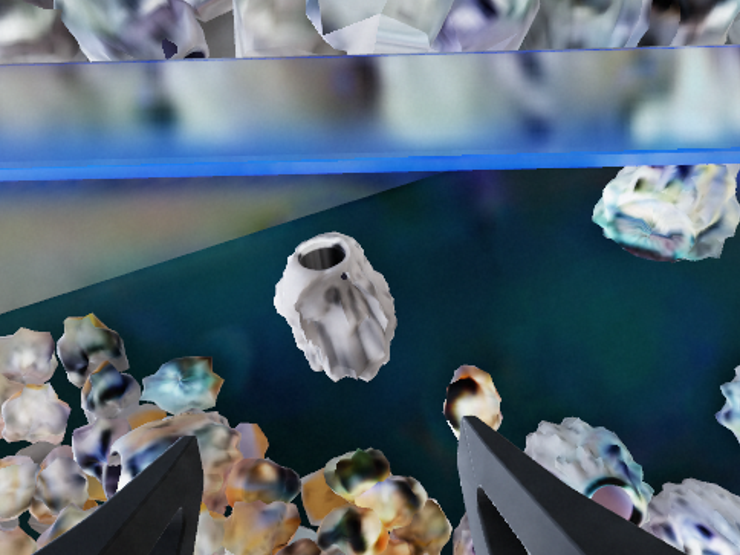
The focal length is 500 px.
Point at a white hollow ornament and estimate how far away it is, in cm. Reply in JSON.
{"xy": [337, 337], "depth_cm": 15.8}
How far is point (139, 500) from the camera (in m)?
0.081
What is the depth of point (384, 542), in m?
0.161
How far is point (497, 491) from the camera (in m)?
0.087
